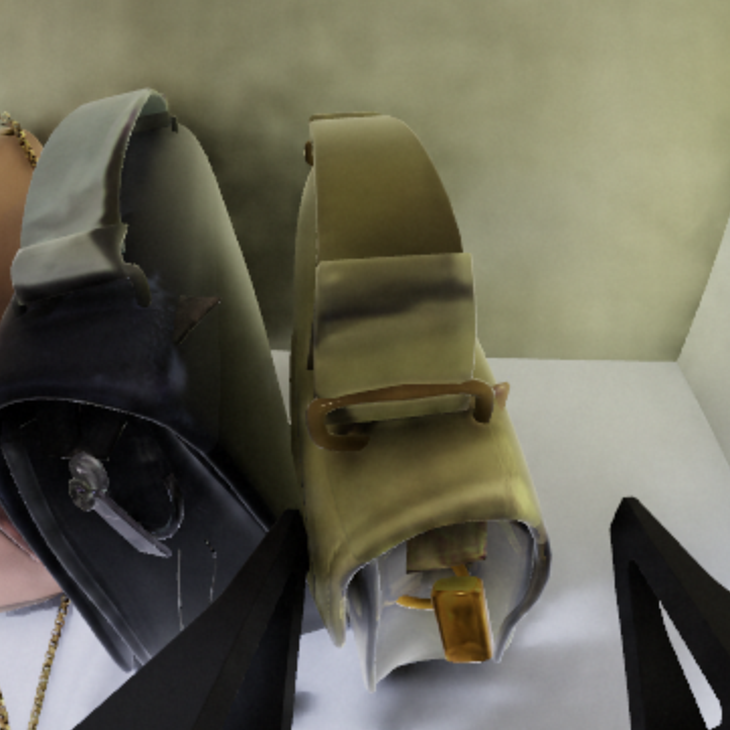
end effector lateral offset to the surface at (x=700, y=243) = Right: 162 mm
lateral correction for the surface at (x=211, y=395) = Left
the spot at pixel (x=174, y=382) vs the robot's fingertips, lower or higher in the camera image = Higher
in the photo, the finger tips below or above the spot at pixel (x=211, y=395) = Below
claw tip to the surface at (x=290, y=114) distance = 220 mm
